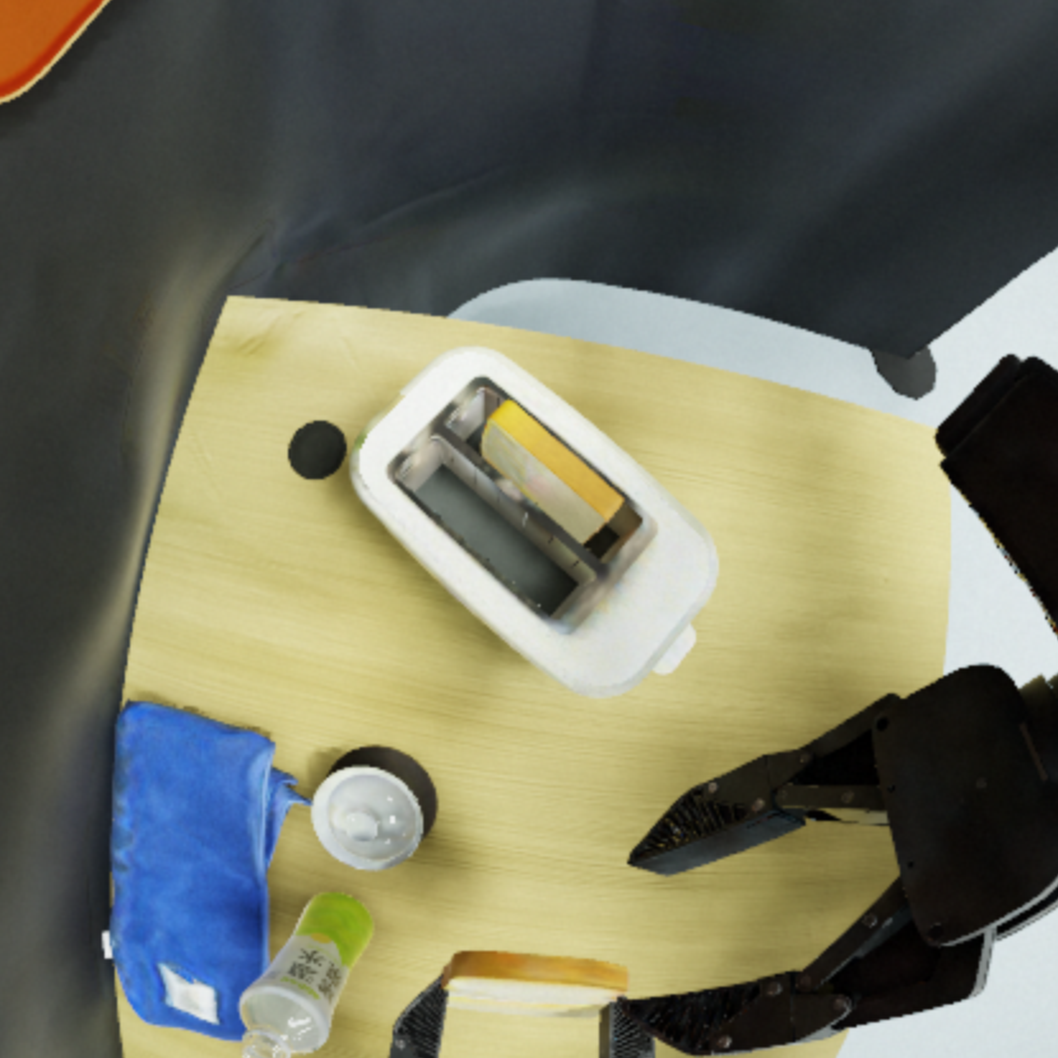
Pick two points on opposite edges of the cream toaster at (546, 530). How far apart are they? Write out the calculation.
Physical span ≈ 24.7 cm
Endpoints: (397, 395), (685, 656)
Span in the image = √((685 − 397)² + (656 − 395)²) = 389 px
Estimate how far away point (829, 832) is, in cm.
44.3
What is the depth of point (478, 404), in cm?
38.1
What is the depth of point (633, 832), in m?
0.445
